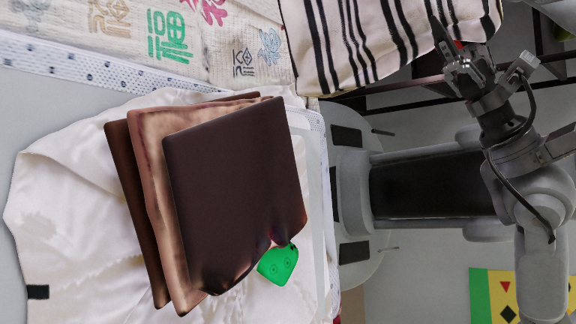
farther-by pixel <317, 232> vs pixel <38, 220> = 19 in
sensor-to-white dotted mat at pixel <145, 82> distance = 34 in
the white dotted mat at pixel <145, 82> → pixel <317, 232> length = 20 in
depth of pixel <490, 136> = 31 in
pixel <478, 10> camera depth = 30 in
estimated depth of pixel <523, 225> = 31 in
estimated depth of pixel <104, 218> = 30 in
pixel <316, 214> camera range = 46 in
